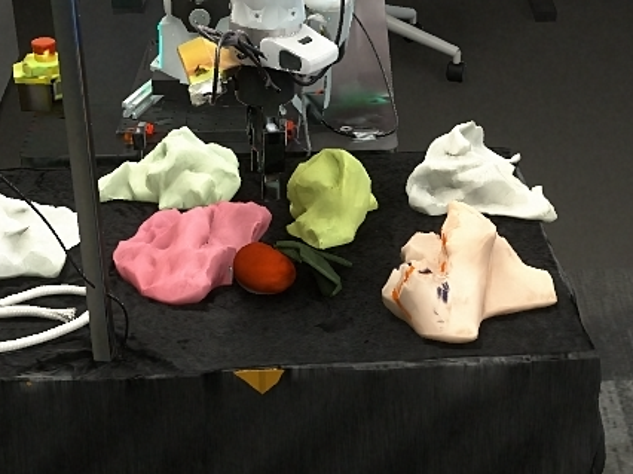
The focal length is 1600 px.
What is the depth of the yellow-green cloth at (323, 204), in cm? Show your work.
Physical span ≈ 12.9 cm
Opposite edges: (300, 237), (356, 160)
Span in the image = √((356 - 300)² + (237 - 160)²) = 95 px
Depth = focal length · physical span / span in the image = 1600 · 12.9 / 95 = 217.3 cm
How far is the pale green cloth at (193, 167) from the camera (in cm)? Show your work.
Physical span ≈ 18.1 cm
Opposite edges: (112, 171), (239, 165)
Span in the image = √((239 - 112)² + (171 - 165)²) = 127 px
Depth = focal length · physical span / span in the image = 1600 · 18.1 / 127 = 228.0 cm
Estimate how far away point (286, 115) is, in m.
2.617
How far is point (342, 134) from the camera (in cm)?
256.4
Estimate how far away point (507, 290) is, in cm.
199.8
